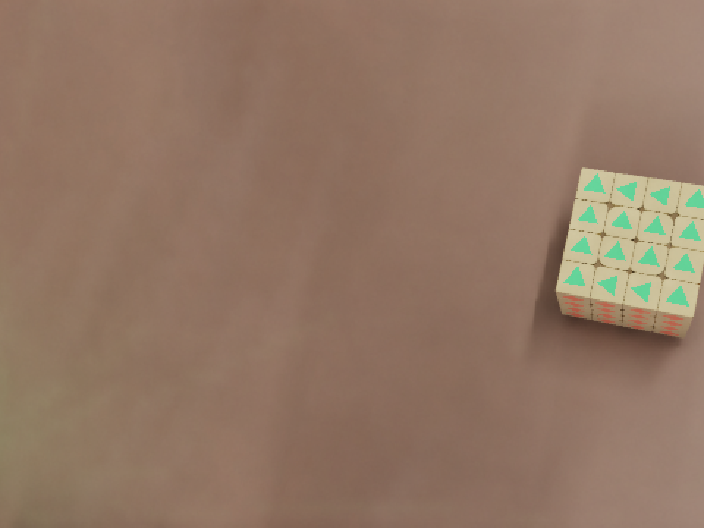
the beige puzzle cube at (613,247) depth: 17.2 inches
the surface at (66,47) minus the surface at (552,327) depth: 4.7 inches
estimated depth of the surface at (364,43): 22.0 inches
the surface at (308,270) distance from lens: 21.0 inches
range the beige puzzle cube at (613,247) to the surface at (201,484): 9.9 inches
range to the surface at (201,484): 20.6 inches
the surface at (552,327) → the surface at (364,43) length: 7.8 inches
